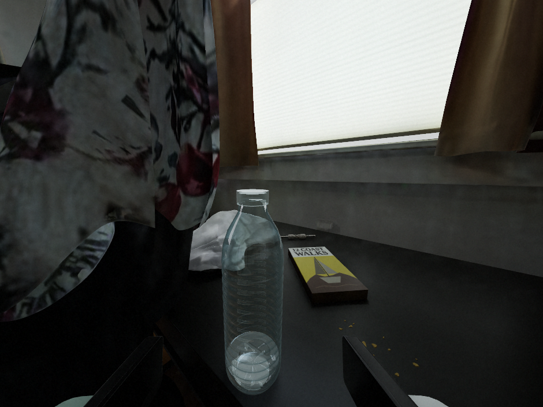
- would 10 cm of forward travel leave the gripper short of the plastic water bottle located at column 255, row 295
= No
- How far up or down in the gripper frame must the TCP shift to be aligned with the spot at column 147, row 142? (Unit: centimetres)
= 12 up
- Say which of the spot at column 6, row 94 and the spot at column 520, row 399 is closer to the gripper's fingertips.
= spot at column 520, row 399
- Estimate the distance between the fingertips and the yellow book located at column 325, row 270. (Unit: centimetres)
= 31
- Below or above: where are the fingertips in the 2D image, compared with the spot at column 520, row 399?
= Above
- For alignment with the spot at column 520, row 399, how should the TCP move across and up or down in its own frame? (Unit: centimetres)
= 26 right / 11 down
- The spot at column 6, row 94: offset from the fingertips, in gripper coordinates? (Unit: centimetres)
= 31 left / 21 up / 11 forward
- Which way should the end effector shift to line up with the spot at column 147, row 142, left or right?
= left
